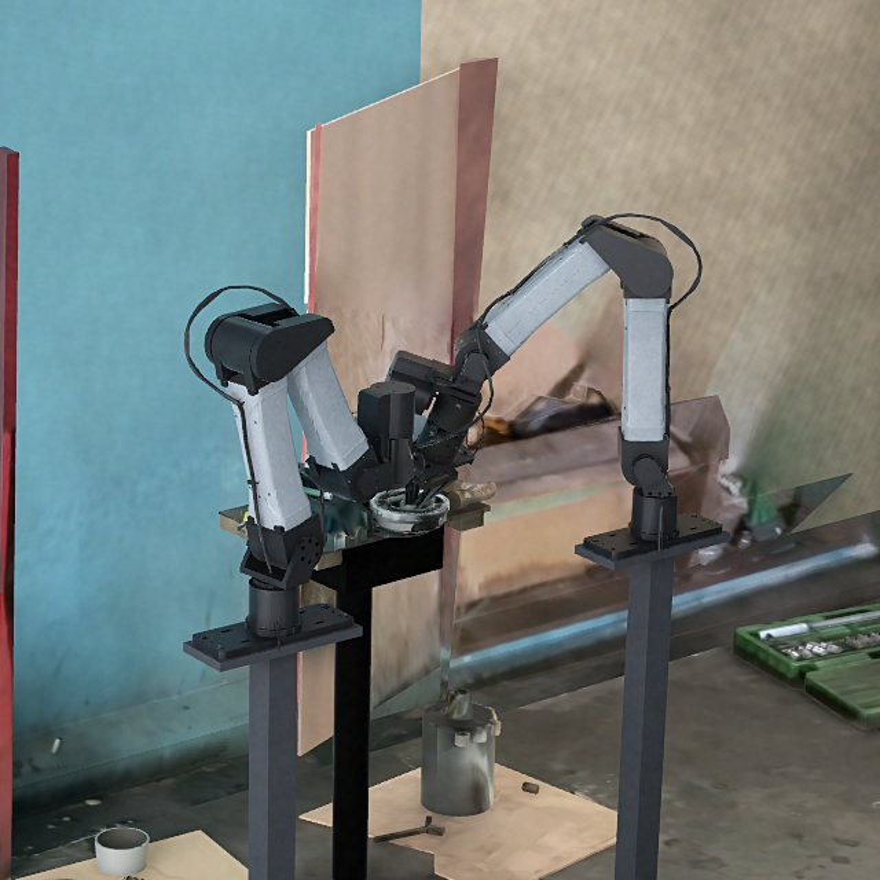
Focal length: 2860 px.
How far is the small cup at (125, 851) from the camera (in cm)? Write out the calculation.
Actual size: about 7.4 cm
Edge pixels: (96, 851), (148, 851)
Size in the image = 148 - 96 = 52 px
Depth = focal length * actual size / size in the image = 2860 * 7.4 / 52 = 407.0 cm
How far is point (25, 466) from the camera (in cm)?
428.9
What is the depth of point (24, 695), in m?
4.393
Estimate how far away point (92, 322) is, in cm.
429.9
